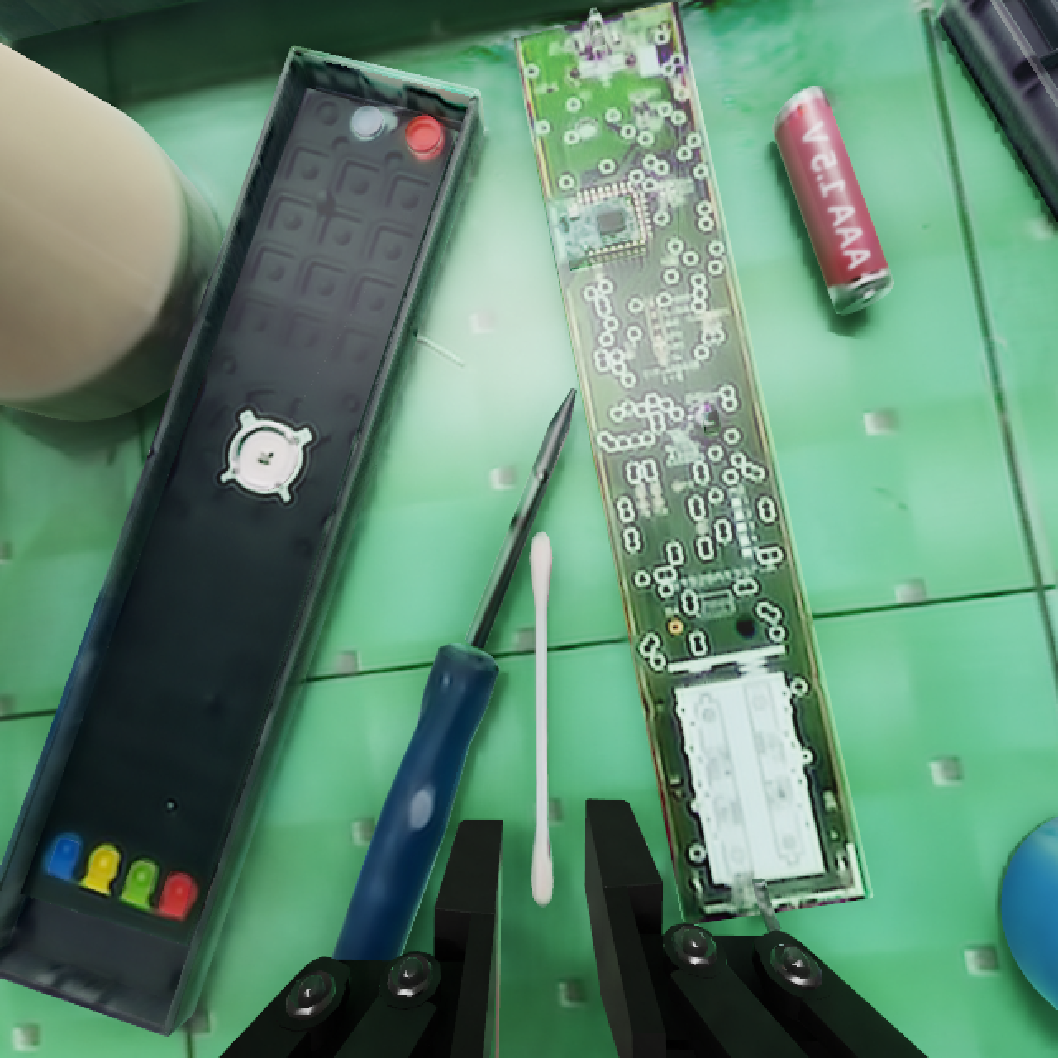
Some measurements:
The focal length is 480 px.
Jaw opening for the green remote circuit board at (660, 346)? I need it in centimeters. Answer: 3.7 centimeters
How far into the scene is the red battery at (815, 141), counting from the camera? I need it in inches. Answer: 3.7 inches
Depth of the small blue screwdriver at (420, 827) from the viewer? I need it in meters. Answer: 0.092 meters
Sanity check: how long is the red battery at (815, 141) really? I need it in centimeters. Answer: 4.5 centimeters
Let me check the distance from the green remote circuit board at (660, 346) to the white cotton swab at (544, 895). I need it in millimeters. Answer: 114 millimeters
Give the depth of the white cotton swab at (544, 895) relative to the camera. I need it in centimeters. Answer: 9.5 centimeters
